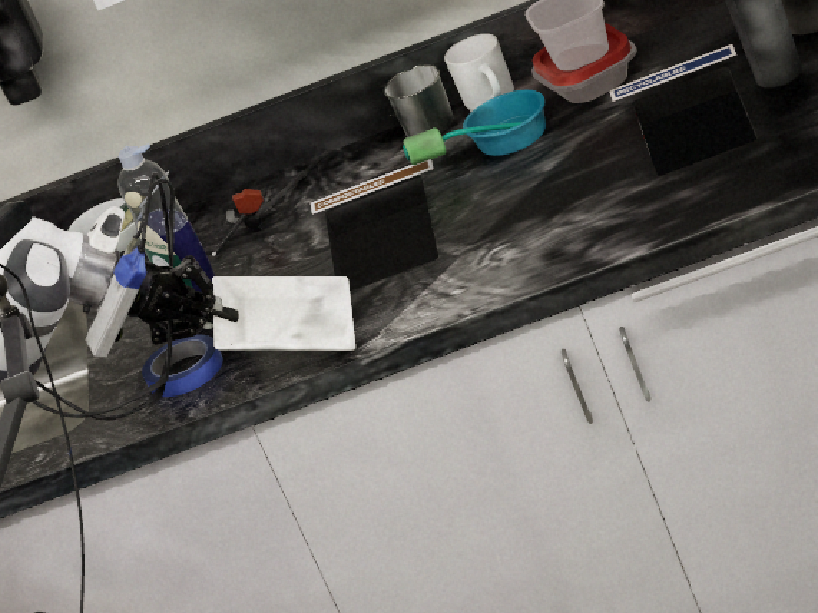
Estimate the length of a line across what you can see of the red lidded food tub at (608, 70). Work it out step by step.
Physical size ≈ 13.8 cm
Edge pixels: (543, 83), (635, 47)
Size in the image = √((635 - 543)² + (83 - 47)²) = 99 px
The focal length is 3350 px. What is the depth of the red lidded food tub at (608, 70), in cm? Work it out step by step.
Depth = focal length × physical size / size in the image = 3350 × 13.8 / 99 = 467.0 cm
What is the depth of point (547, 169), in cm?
453.5
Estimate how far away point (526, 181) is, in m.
4.531
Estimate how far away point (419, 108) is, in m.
4.704
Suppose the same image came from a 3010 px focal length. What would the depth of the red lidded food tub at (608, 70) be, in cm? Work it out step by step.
Depth = focal length × physical size / size in the image = 3010 × 13.8 / 99 = 419.6 cm
